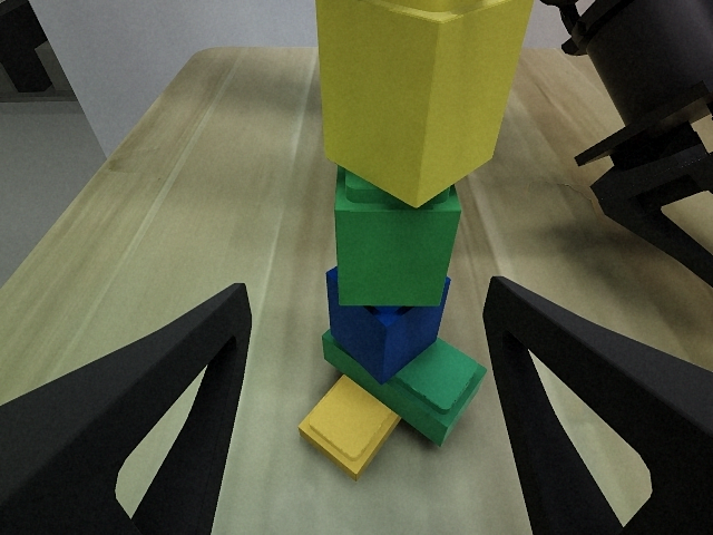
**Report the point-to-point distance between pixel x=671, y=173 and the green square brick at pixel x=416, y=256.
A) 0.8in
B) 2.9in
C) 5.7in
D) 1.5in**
C

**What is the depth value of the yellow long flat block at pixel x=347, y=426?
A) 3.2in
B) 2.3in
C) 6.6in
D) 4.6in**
C

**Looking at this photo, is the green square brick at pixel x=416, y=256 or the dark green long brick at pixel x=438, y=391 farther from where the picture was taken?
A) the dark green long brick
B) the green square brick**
A

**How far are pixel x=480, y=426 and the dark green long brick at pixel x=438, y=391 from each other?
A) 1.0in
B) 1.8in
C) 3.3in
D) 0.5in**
B

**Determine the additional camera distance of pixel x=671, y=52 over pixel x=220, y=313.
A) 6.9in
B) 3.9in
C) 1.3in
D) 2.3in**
B

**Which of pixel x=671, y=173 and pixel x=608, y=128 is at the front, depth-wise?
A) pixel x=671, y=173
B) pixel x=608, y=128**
A

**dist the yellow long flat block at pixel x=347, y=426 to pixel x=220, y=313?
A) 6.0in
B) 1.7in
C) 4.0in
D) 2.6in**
C

